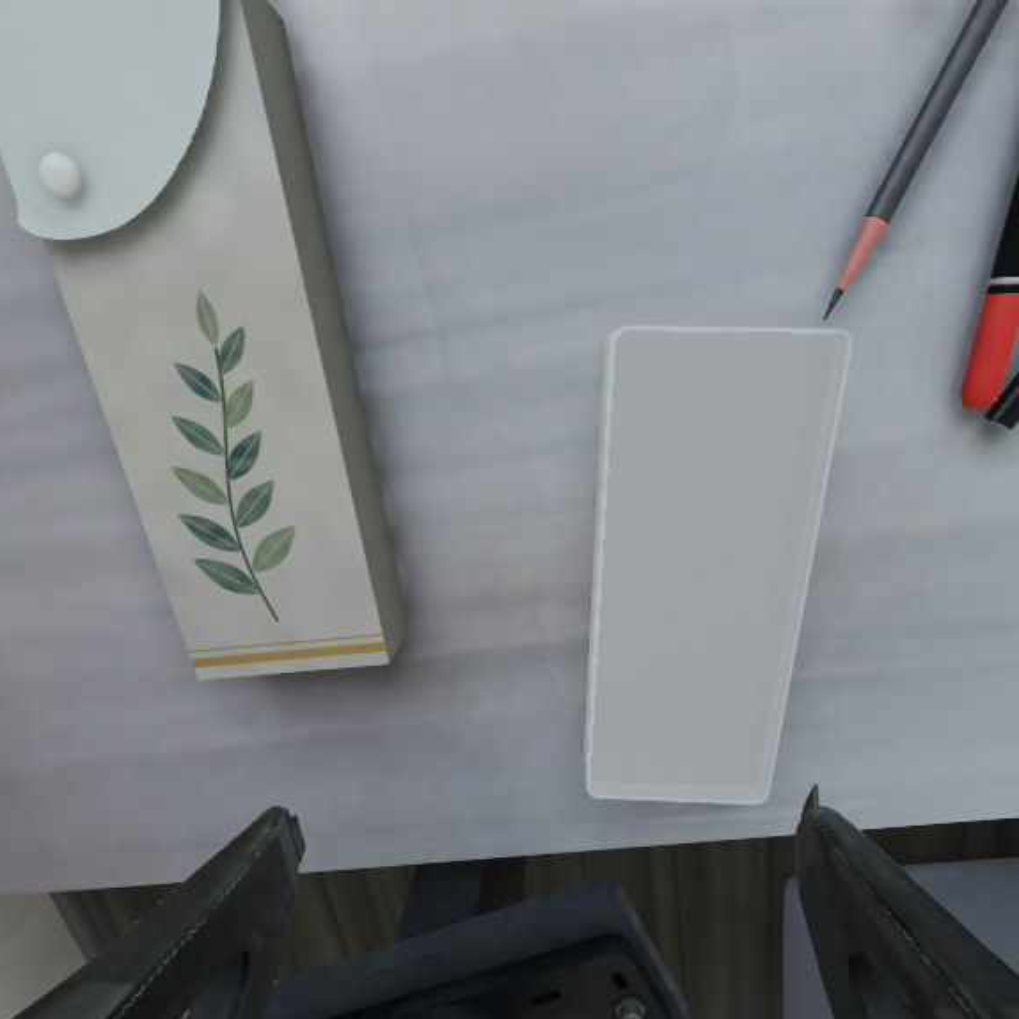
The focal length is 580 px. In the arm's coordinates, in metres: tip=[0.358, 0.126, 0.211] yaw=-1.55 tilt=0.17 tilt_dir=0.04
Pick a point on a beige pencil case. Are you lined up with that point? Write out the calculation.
Beige pencil case: at (201, 286)
Spot straight below the gripper: (553, 572)
Offset right in the picture: about -0.098 m
Offset up in the picture: about 0.094 m
Picture right, in the arm's axes = (cos(yaw), sin(yaw)) = (cos(-1.55), sin(-1.55)) = (0.021, -1.000)
Picture up, in the arm's axes = (-sin(yaw), cos(yaw)) = (1.000, 0.021)
Move = offset right * picture right + offset up * picture up = -0.098 * (0.021, -1.000) + 0.094 * (1.000, 0.021) = (0.092, 0.100) m
Target = tip + move = (0.358, 0.126) + (0.092, 0.100) = (0.450, 0.226) m
Distance to move = sqrt(0.092^2 + 0.100^2) = 0.136 m
Lined up (within 0.02 m)? 0.136 >= 0.02, so no
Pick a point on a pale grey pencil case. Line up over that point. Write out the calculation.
Pale grey pencil case: at (705, 675)
Spot straight below the gripper: (553, 572)
Offset right in the picture: about 0.053 m
Offset up in the picture: about -0.028 m
Picture right, in the arm's axes = (cos(yaw), sin(yaw)) = (cos(-1.55), sin(-1.55)) = (0.021, -1.000)
Picture up, in the arm's axes = (-sin(yaw), cos(yaw)) = (1.000, 0.021)
Move = offset right * picture right + offset up * picture up = 0.053 * (0.021, -1.000) + (-0.028) * (1.000, 0.021) = (-0.027, -0.054) m
Target = tip + move = (0.358, 0.126) + (-0.027, -0.054) = (0.331, 0.072) m
Distance to move = sqrt((-0.027)^2 + (-0.054)^2) = 0.060 m
Lined up to begin with (within 0.02 m)? 0.060 >= 0.02, so no
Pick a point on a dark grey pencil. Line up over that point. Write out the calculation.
Dark grey pencil: at (947, 80)
Spot straight below the gripper: (553, 572)
Offset right in the picture: about 0.106 m
Offset up in the picture: about 0.146 m
Picture right, in the arm's axes = (cos(yaw), sin(yaw)) = (cos(-1.55), sin(-1.55)) = (0.021, -1.000)
Picture up, in the arm's axes = (-sin(yaw), cos(yaw)) = (1.000, 0.021)
Move = offset right * picture right + offset up * picture up = 0.106 * (0.021, -1.000) + 0.146 * (1.000, 0.021) = (0.148, -0.103) m
Target = tip + move = (0.358, 0.126) + (0.148, -0.103) = (0.506, 0.023) m
Distance to move = sqrt(0.148^2 + (-0.103)^2) = 0.180 m
Lined up to begin with (within 0.02 m)? 0.180 >= 0.02, so no
